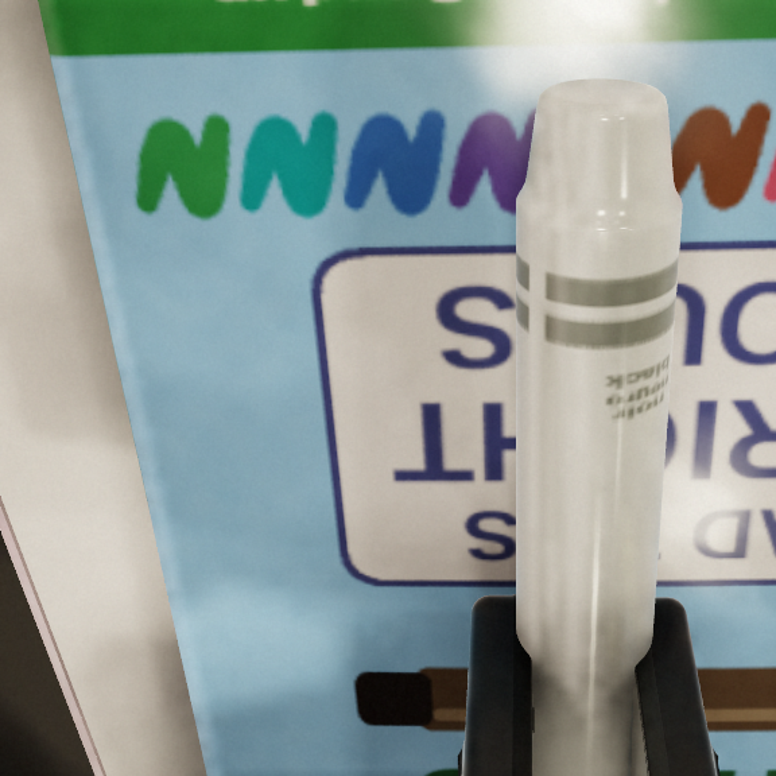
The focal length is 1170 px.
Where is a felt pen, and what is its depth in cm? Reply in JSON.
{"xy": [575, 421], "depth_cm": 10.3}
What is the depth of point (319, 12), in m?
0.121
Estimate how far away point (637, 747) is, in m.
0.117
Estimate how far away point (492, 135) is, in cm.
12.8
